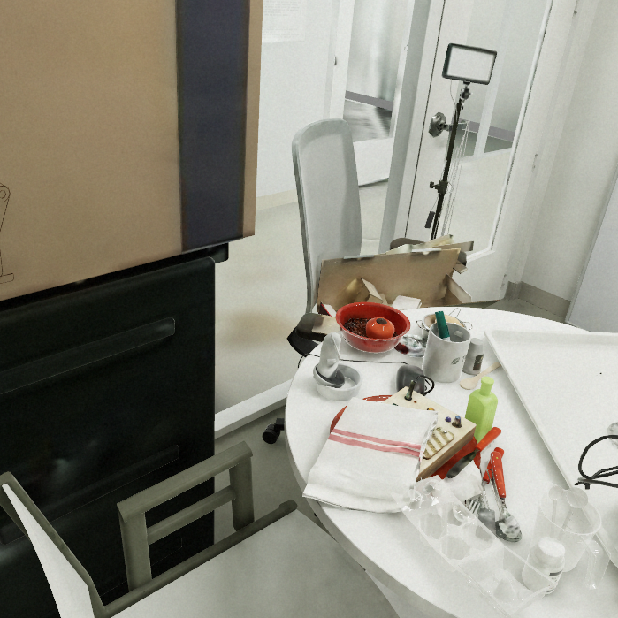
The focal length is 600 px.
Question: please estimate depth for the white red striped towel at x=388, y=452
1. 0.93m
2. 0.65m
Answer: 1

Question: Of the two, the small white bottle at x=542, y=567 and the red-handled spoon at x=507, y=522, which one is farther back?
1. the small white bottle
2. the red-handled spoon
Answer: 2

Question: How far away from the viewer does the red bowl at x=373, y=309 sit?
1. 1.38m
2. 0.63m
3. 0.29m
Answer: 1

